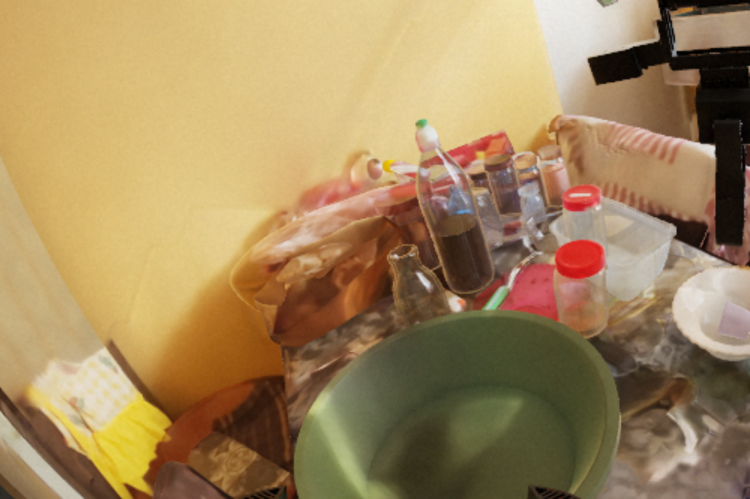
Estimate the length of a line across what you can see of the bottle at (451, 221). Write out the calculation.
True span: about 7.4 cm
Edges: (429, 229), (478, 212)
Span in pixels = sqrt((478 - 429)^2 + (229 - 212)^2) = 52 px
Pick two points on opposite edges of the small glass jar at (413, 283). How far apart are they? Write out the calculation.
True span: about 5.9 cm
Edges: (393, 290), (436, 276)
Span in pixels = sqrt((436 - 393)^2 + (290 - 276)^2) = 45 px
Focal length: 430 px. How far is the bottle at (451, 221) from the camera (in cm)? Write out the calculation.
Depth = focal length * true span / span in pixels = 430 * 7.4 / 52 = 61.2 cm
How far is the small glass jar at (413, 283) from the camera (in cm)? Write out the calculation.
Depth = focal length * true span / span in pixels = 430 * 5.9 / 45 = 56.4 cm
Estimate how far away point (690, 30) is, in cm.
87.3
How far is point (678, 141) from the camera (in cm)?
64.6
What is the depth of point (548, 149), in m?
0.769
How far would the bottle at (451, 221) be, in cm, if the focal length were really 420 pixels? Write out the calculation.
Depth = focal length * true span / span in pixels = 420 * 7.4 / 52 = 59.8 cm
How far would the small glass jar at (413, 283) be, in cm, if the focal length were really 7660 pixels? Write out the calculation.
Depth = focal length * true span / span in pixels = 7660 * 5.9 / 45 = 1004.3 cm
